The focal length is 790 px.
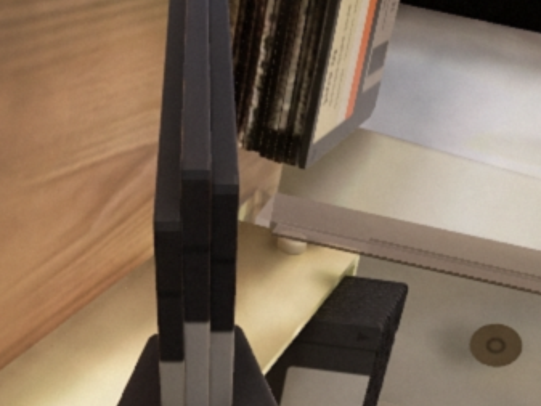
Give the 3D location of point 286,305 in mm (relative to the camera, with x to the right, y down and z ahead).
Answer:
(6, 39, 305)

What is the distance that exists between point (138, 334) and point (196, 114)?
0.195 meters

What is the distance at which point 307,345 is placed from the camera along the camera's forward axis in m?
0.317

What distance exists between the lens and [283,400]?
32.7 centimetres

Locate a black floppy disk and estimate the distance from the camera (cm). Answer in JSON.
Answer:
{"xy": [199, 323], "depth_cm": 9.7}

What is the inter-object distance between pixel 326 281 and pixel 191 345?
9.05 inches

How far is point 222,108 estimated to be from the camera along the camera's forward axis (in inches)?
3.79

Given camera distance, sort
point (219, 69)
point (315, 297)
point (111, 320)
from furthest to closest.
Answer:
point (315, 297) → point (111, 320) → point (219, 69)

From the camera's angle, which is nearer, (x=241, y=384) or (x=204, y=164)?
(x=204, y=164)

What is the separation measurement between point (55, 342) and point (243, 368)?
15.8 cm

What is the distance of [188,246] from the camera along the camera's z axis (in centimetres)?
8.9

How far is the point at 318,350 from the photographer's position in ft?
1.043

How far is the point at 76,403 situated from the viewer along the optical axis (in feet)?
0.780

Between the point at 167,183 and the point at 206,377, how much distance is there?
0.028m

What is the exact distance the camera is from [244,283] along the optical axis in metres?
0.315

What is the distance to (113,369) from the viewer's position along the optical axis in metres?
0.255

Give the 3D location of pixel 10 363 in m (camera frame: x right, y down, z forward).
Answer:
(-0.082, 0.051, 0.248)

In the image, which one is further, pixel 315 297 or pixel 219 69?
pixel 315 297
